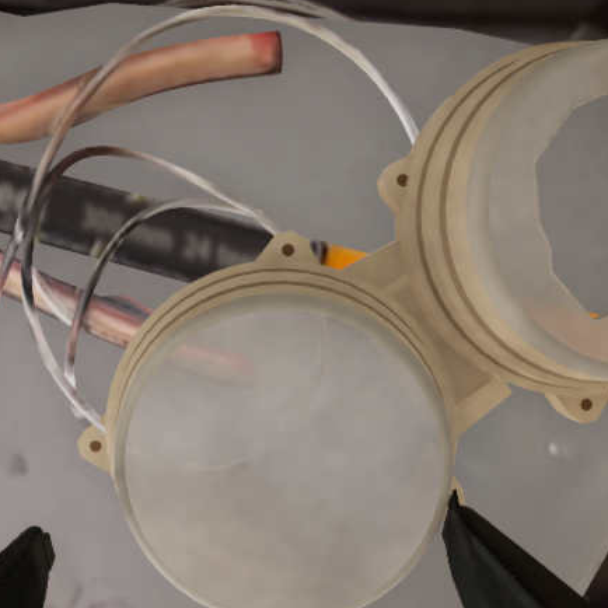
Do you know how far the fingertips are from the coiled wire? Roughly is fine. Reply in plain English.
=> Around 11 cm, I'd say.
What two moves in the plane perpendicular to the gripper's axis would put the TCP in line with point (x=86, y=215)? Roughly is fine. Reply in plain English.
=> You'd go 5 cm left and 6 cm up.
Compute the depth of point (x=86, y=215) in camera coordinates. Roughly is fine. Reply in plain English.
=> 12 cm, roughly.
